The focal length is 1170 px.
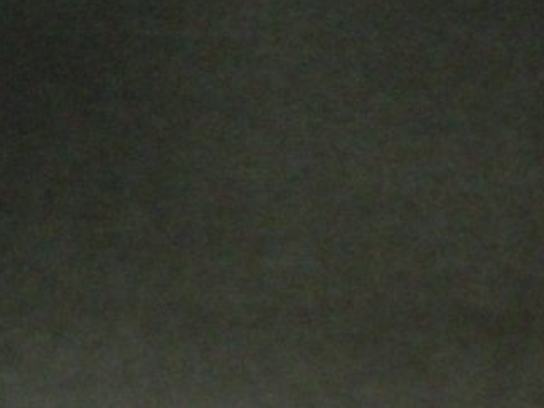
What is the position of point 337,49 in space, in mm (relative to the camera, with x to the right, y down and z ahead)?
(50, -115, 884)

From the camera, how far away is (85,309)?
73.5cm

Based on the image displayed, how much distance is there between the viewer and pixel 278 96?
0.853 meters

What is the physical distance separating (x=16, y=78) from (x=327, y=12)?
0.238 meters

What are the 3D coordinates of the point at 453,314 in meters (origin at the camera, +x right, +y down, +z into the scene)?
(0.113, 0.068, 0.718)

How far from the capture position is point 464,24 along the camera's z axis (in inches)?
35.32

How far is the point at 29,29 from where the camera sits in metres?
0.912

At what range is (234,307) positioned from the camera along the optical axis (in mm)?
730

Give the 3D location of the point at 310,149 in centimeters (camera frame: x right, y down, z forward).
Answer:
(2.7, -3.8, 81.7)

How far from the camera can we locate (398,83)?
33.74 inches

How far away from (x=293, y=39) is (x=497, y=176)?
0.653 ft

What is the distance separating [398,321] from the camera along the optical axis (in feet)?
2.351

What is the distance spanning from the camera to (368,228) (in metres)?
0.767

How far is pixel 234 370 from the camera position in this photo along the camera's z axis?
0.699 meters

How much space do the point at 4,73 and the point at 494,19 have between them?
1.209 feet

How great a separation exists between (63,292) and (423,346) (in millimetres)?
228
